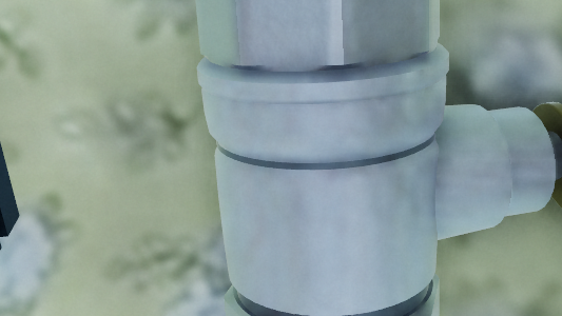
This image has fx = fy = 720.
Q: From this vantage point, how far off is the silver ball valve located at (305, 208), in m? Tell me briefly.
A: The depth of the silver ball valve located at (305, 208) is 0.103 metres.
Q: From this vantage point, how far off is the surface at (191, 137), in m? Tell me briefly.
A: The depth of the surface at (191, 137) is 0.138 metres.
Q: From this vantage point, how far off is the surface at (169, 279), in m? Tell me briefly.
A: The depth of the surface at (169, 279) is 0.147 metres.
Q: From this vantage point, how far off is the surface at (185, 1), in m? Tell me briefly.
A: The depth of the surface at (185, 1) is 0.130 metres.
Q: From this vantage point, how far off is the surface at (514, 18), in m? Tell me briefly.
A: The depth of the surface at (514, 18) is 0.132 metres.
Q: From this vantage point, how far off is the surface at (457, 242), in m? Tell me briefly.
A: The depth of the surface at (457, 242) is 0.146 metres.
